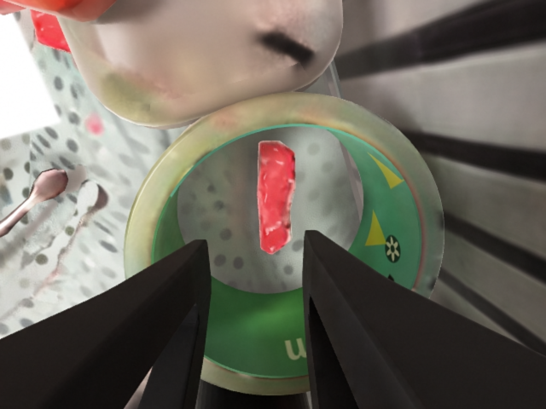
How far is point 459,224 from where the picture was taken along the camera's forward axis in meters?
0.112

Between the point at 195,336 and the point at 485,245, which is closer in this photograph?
the point at 195,336

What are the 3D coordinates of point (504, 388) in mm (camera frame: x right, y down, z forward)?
(15, 12, 24)

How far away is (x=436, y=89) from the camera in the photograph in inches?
3.86

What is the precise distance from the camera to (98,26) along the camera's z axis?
0.241 feet

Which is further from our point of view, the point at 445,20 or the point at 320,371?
the point at 445,20

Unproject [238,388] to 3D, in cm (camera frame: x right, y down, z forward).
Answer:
(-1.0, 5.6, 11.1)

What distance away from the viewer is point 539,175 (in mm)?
75

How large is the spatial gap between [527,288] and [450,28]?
6.6cm

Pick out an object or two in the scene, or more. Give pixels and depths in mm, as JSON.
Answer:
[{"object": "red wax strip", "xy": [276, 216], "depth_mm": 140}, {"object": "wax spatula", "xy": [52, 180], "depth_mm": 129}, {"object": "tape roll", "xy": [392, 197], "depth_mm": 116}]

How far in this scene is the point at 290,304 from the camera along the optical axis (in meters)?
0.147

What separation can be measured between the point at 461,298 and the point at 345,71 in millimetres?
100

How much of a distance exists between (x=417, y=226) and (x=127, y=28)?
0.282 feet

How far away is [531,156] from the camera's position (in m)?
0.075

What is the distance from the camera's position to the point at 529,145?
0.244ft

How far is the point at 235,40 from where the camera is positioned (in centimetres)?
7.7

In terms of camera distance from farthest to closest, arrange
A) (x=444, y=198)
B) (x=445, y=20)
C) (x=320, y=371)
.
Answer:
1. (x=444, y=198)
2. (x=445, y=20)
3. (x=320, y=371)
